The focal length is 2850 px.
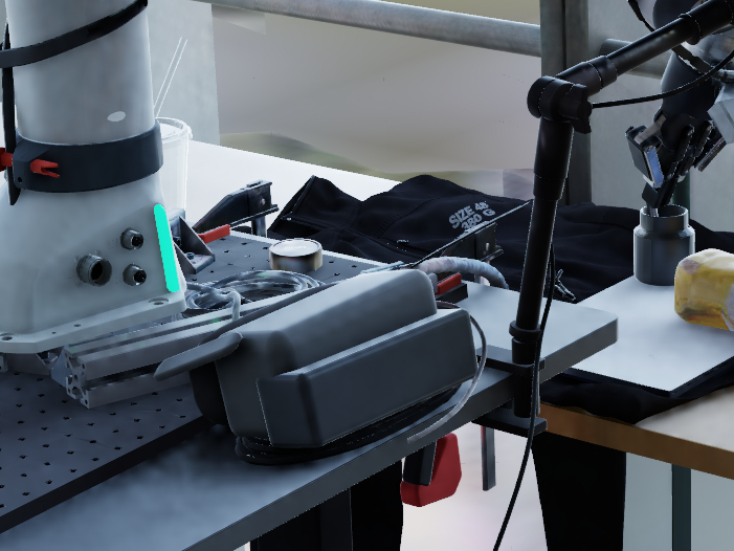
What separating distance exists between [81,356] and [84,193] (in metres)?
0.13

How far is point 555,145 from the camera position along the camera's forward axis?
2.23 meters

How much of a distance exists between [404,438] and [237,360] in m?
0.15

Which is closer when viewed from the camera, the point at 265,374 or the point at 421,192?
the point at 265,374

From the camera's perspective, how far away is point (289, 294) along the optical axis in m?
2.36

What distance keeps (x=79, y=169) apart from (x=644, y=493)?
4.145 feet

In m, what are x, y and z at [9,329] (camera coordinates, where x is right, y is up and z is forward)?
(-0.278, -0.042, 2.218)

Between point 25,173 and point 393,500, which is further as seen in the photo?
point 393,500

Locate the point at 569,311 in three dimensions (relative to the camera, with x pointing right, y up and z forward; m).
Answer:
(0.174, -0.031, 2.449)

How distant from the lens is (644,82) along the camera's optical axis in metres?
3.17

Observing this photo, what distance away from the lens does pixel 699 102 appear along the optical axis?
267.7cm

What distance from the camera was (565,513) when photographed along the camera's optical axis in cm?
320.2

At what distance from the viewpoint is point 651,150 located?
8.843 ft

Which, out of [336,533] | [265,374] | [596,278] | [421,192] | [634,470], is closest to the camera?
[265,374]

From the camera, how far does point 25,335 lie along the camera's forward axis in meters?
2.21

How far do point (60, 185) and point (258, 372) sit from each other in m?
0.23

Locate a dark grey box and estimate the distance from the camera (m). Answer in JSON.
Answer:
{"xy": [305, 365], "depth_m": 2.138}

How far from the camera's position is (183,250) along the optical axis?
2.58 metres
